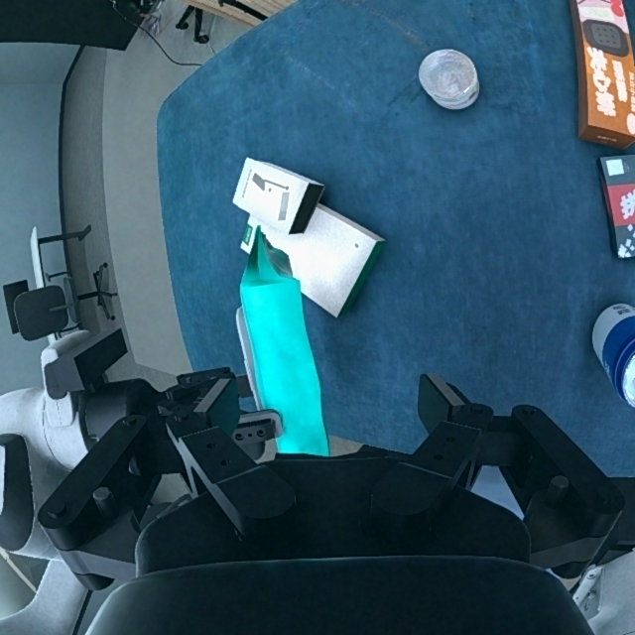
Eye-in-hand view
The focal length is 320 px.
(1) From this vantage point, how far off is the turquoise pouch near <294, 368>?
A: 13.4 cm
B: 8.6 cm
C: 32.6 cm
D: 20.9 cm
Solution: D
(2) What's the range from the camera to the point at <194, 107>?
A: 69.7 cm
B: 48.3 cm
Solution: B
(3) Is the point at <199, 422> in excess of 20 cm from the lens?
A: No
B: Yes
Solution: A
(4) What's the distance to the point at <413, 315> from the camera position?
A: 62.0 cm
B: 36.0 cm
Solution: B
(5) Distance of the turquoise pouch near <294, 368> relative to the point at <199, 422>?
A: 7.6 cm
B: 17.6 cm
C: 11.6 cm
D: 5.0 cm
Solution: C
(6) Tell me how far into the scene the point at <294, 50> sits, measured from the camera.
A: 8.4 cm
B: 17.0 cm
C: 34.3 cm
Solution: C
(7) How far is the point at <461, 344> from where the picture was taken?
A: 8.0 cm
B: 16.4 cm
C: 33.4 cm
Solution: C
